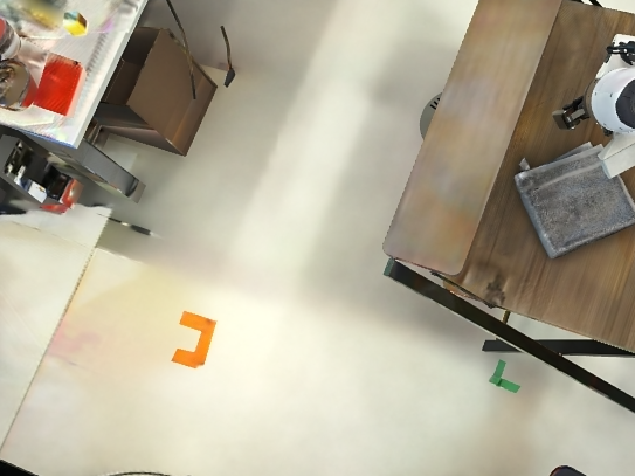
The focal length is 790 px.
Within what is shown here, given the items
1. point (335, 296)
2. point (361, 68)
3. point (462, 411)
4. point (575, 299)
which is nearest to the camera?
point (575, 299)

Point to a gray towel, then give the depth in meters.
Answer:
(578,200), 1.402 meters

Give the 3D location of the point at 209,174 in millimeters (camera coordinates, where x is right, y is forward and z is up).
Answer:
(-331, 2479, 195)

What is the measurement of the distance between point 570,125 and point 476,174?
0.205m

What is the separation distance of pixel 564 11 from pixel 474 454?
3.655ft

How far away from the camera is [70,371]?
241.0cm

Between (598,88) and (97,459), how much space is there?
5.922 feet

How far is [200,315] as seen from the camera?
2.348m

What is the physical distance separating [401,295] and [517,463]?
0.542 meters

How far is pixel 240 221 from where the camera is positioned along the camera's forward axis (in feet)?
7.883

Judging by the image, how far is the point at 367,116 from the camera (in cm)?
239.0

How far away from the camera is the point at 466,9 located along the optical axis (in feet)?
7.892

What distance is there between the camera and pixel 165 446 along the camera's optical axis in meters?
2.258

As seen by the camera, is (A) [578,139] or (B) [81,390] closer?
(A) [578,139]

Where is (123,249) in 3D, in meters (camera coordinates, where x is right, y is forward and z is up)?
(-0.597, 2.485, -0.037)

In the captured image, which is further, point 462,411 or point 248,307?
point 248,307

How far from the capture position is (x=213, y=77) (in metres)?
2.582

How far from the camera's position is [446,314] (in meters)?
2.147
